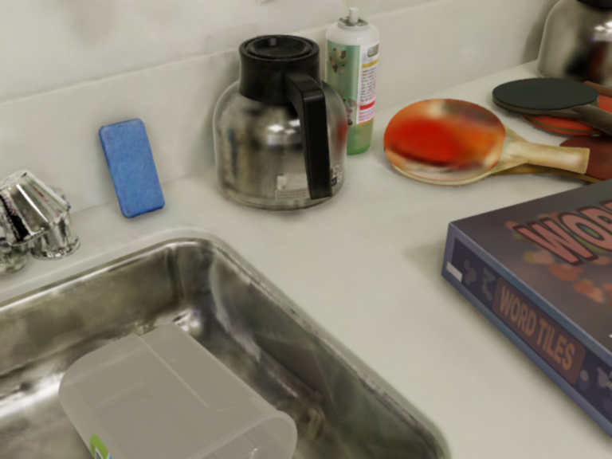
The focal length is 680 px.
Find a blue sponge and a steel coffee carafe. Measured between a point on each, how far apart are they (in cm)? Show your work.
Blue sponge: pixel (120, 143), depth ≈ 76.0 cm
Steel coffee carafe: pixel (284, 166), depth ≈ 76.2 cm
Offset in the image plane ≈ 18.6 cm
Depth offset = 76.2 − 76.0 = 0.2 cm
Total distance = √(offset in the image plane² + depth offset²) = √(18.6² + 0.2²) = 18.6 cm
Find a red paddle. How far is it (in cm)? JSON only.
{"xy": [436, 145], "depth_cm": 88.2}
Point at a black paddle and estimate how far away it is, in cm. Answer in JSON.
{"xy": [552, 99], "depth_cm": 101.5}
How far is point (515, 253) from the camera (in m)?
0.616
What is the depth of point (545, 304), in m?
0.558
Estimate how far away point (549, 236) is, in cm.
64.0
